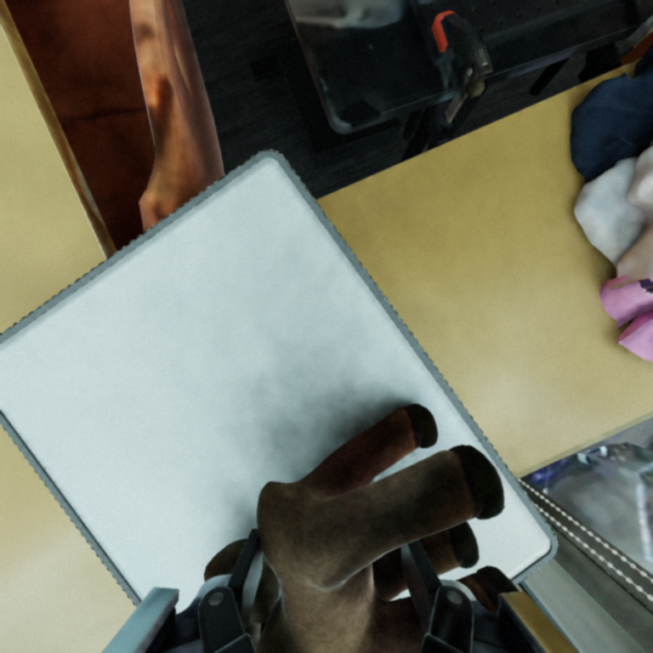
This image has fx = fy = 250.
Measured along the approach axis, the fingertips are short of the pink clothing near 641,328 by 6 inches.
From the lens, the surface at 344,111 is about 13 inches away.
To bring the fingertips to the surface at 136,545, the gripper must move 5 inches to the left, 1 inch down and 1 inch forward.
